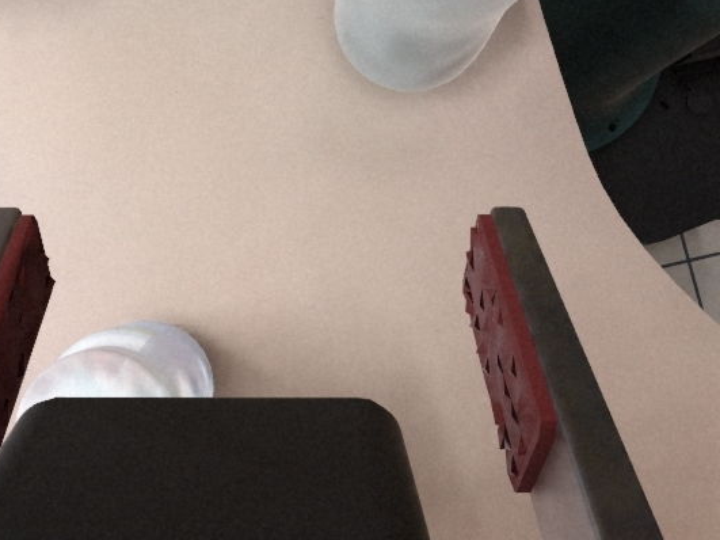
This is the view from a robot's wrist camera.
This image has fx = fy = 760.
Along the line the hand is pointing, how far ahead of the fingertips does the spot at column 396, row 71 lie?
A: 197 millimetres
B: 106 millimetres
A

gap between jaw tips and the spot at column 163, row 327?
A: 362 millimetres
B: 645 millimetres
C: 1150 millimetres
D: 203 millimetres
D

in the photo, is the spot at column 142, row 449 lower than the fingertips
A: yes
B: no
A

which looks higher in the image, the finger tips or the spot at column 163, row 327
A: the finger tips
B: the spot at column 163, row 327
A

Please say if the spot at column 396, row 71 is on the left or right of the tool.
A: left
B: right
B

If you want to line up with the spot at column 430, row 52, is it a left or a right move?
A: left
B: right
B

